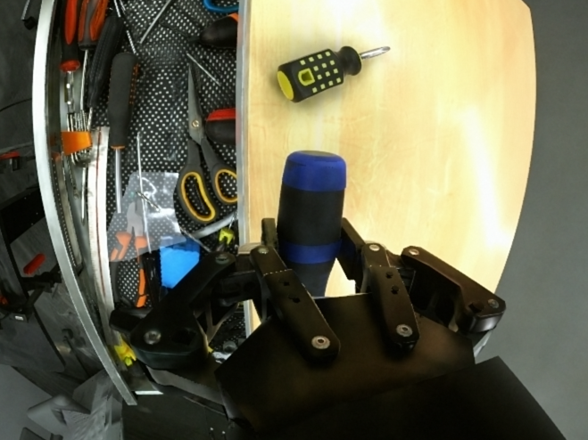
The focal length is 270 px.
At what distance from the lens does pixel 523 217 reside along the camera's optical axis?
21.42 inches

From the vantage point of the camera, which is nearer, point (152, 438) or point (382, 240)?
point (382, 240)

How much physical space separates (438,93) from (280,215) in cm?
21.3

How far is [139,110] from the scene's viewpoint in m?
0.25

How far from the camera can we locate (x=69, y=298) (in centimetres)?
96.5

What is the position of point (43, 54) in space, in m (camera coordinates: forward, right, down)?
(0.146, -0.245, -0.161)

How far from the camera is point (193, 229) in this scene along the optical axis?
1.048 ft

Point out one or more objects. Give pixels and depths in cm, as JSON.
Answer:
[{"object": "black yellow handled scissors", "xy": [220, 165], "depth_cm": 29.5}, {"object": "clear plastic bag", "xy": [150, 230], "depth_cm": 27.1}, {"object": "dark grey screwdriver", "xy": [116, 117], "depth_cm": 22.1}]

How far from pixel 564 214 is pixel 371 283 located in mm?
726

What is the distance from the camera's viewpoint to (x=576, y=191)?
0.40 metres

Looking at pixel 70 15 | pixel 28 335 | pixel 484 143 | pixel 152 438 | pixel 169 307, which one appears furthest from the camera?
pixel 152 438

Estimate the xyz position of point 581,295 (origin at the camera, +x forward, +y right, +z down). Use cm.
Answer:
(37.5, 70.3, 18.9)

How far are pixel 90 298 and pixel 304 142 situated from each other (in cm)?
34.0

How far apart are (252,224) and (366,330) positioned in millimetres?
148

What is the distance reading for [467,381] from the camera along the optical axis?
33 millimetres

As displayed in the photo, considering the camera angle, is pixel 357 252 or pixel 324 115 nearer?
pixel 357 252

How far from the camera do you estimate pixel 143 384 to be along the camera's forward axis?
0.34 metres

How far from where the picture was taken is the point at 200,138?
0.28 meters
